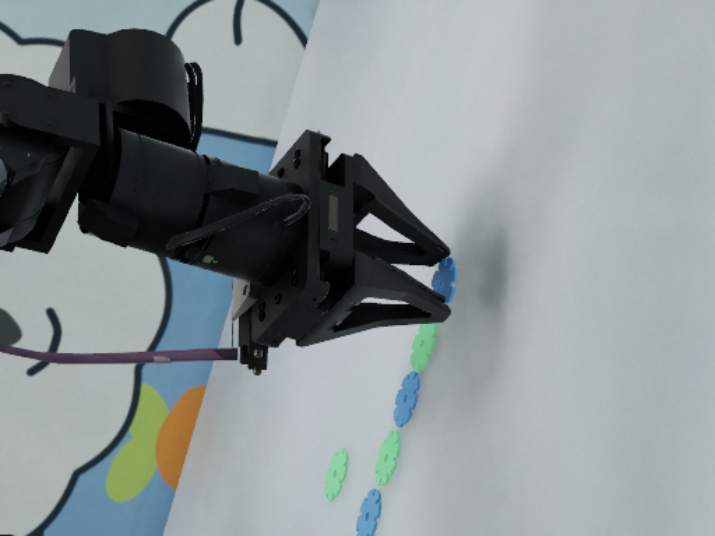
### For this image, determine the depth of the blue snowflake block located at column 450, row 277.
A. 0.8m
B. 2.3m
C. 1.3m
C. 1.3m

### Compare the depth of point column 316, row 127 and point column 161, row 92; which is closer to the camera?
A. point column 316, row 127
B. point column 161, row 92
B. point column 161, row 92

### Depth of the green snowflake block located at column 425, row 337 from the viewer?
A. 1.4m
B. 0.8m
C. 2.4m
D. 0.5m
A. 1.4m

### Is point column 693, row 341 or point column 281, row 320 the nearer one?
A. point column 281, row 320
B. point column 693, row 341
B. point column 693, row 341

### Please report the distance between the lens and point column 314, row 519.
A. 0.8m
B. 0.4m
C. 1.5m
D. 0.2m
C. 1.5m

### So how far away from us is point column 448, row 476 in this picture?
A. 2.3m
B. 1.3m
B. 1.3m

